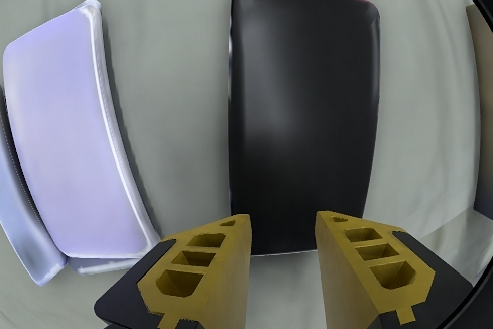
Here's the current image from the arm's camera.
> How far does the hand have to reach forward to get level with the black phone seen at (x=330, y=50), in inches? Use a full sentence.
Along where the gripper points, the separation between its tips and the black phone seen at (x=330, y=50) is 2.3 inches.
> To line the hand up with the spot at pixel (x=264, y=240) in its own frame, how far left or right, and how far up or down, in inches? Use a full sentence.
To line the gripper up with the spot at pixel (x=264, y=240) in its own frame, it should move 0.4 inches to the left and 1.5 inches down.
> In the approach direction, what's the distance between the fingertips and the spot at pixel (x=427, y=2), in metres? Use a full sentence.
The along-axis distance from the fingertips to the spot at pixel (x=427, y=2) works out to 0.098 metres.
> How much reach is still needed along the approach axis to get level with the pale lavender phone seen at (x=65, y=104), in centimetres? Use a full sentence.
The remaining forward travel before the fingers are even with the pale lavender phone seen at (x=65, y=104) is 1.7 centimetres.
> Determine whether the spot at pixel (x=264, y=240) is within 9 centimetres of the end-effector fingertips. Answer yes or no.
yes
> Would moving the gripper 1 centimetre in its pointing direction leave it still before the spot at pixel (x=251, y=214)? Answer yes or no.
yes
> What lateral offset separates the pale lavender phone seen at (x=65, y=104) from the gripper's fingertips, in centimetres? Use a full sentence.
With respect to the gripper tips, the lateral displacement of the pale lavender phone seen at (x=65, y=104) is 12.0 centimetres to the left.
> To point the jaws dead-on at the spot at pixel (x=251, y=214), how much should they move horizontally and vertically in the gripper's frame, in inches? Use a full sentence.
Aligning the claw with the spot at pixel (x=251, y=214) in the gripper's frame takes 0.7 inches to the left and 0.7 inches down.
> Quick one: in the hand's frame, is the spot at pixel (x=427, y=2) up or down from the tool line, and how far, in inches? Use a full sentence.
The up/down offset of the spot at pixel (x=427, y=2) from the tool axis, in the gripper's own frame, is 4.9 inches up.
